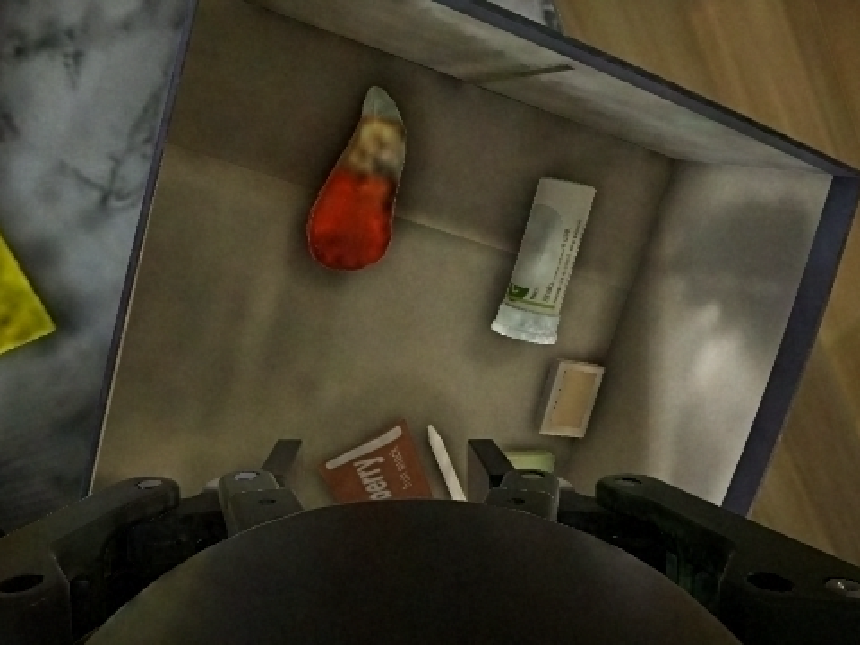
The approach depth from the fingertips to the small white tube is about 0.148m.
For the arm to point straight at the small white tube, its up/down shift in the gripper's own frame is 0.055m up.
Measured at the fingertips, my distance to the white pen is 0.189m.
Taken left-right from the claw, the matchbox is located 0.113m right.
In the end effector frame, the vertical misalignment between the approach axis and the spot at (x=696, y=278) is 0.054m up.
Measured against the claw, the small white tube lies right.
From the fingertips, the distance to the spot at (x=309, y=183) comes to 0.167m.
